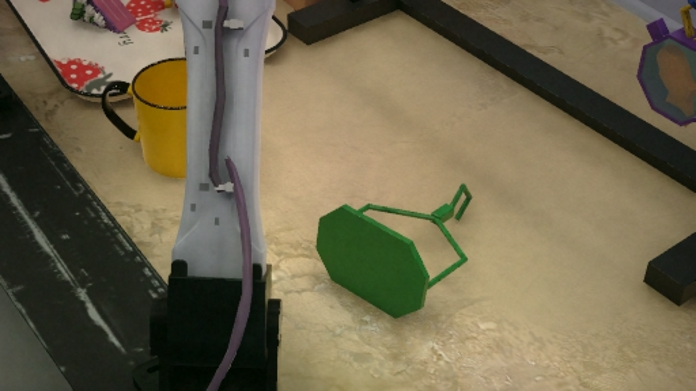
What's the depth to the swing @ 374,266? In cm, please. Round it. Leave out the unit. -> 93
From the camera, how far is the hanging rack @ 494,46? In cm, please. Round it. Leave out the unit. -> 125
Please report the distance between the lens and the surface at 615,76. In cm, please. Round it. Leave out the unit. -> 124
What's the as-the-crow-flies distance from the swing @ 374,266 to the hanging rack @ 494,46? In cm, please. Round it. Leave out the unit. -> 42
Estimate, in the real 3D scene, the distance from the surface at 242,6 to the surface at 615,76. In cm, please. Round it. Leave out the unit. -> 65
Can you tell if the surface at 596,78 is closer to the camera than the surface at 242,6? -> Nope
